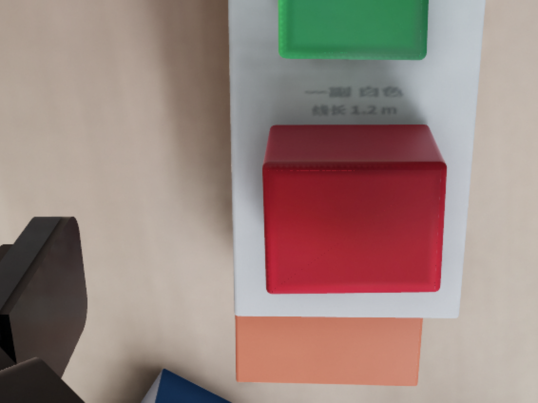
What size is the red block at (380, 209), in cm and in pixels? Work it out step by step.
Actual size ≈ 3.8 cm
Edge pixels: (263, 209), (444, 209)
Size in pixels = 444 - 263 = 181 px
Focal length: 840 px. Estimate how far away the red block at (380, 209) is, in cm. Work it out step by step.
Distance from the camera = focal length * actual size / size in pixels = 840 * 3.8 / 181 = 17.6 cm
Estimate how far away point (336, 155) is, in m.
0.181
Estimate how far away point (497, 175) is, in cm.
33.1
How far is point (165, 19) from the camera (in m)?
0.311
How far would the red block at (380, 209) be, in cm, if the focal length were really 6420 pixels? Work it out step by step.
Distance from the camera = focal length * actual size / size in pixels = 6420 * 3.8 / 181 = 134.8 cm
